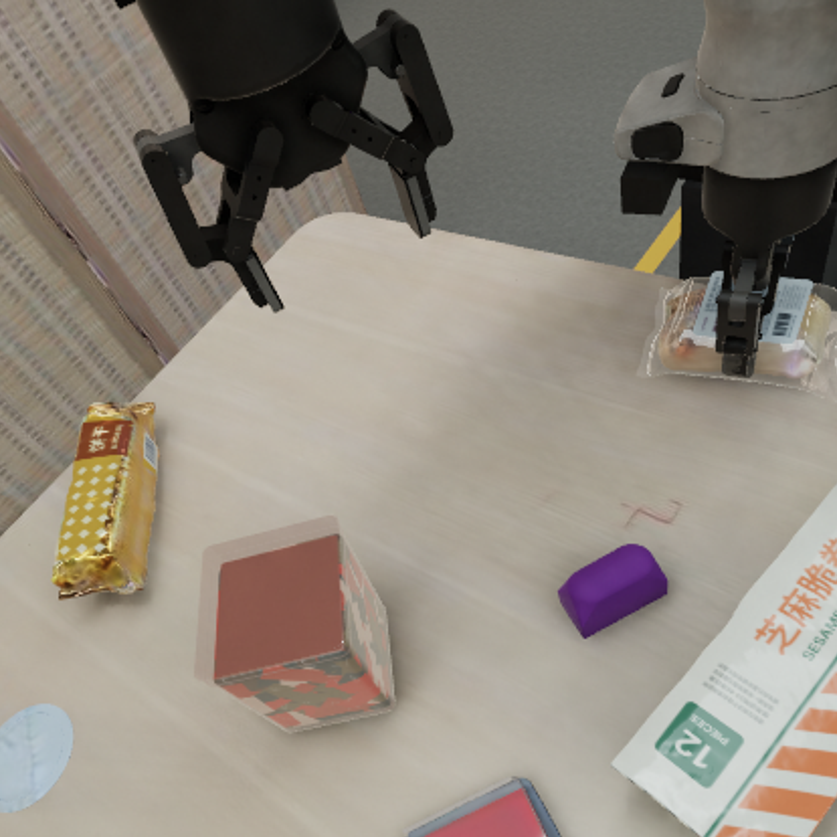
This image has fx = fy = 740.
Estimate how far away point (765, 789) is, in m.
0.353
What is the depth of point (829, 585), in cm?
40.2
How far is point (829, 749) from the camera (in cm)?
35.6
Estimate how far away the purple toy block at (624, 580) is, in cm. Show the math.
Real size ≈ 6.5 cm
Edge pixels: (566, 612), (656, 563)
Apparent size = √((656 − 566)² + (612 − 563)²) = 102 px
Distance from the camera = focal length × real size ÷ apparent size = 740 × 6.5 ÷ 102 = 47.2 cm
